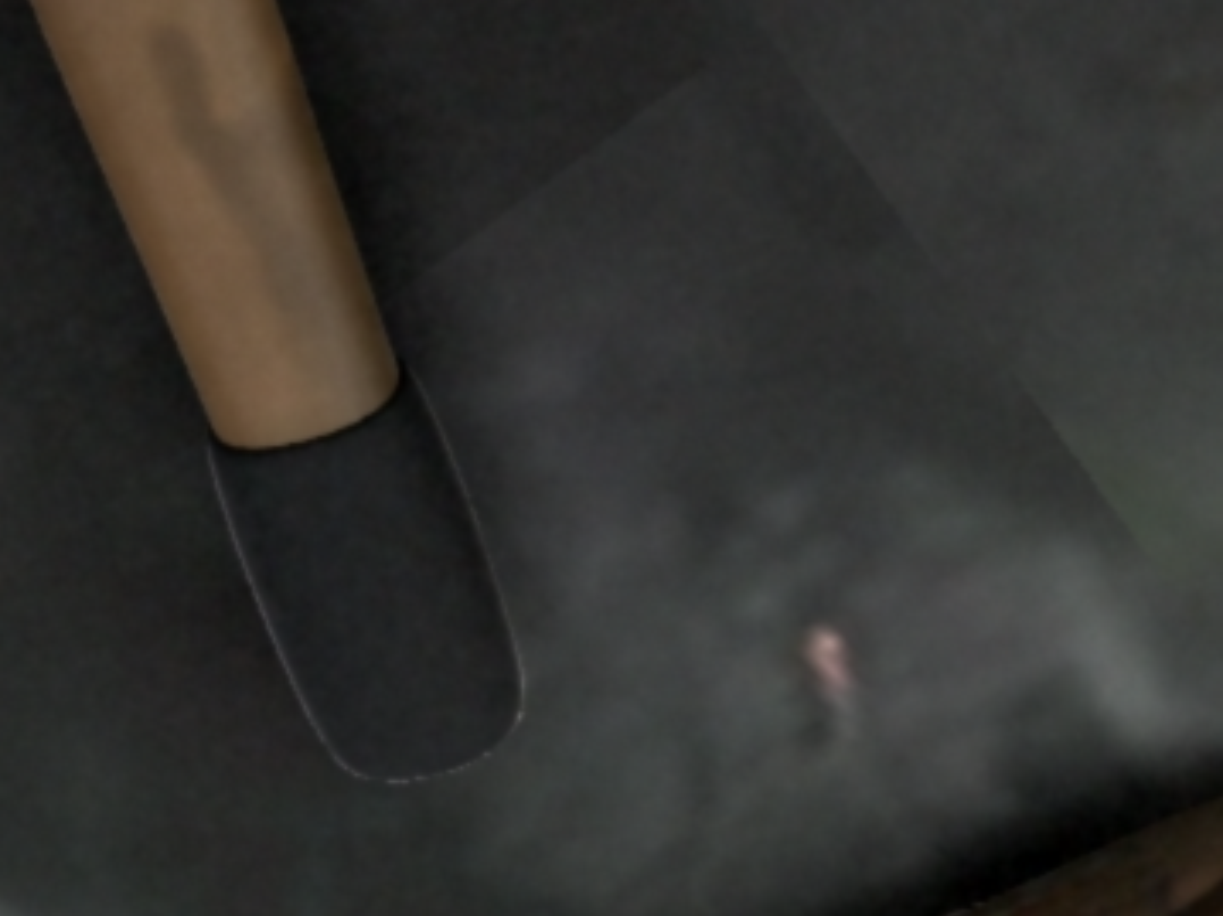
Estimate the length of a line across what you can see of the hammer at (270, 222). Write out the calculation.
Real span ≈ 2.6 cm
Opposite edges: (147, 270), (340, 196)
Span in the image = sqrt((340 - 147)^2 + (270 - 196)^2) = 207 px
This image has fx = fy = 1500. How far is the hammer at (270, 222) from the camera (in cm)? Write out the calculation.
Distance = focal length * real span / span in the image = 1500 * 2.6 / 207 = 18.8 cm
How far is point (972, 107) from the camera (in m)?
0.202
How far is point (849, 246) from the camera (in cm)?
21.2
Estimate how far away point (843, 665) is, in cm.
25.5
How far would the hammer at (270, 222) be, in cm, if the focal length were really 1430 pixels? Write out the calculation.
Distance = focal length * real span / span in the image = 1430 * 2.6 / 207 = 18.0 cm
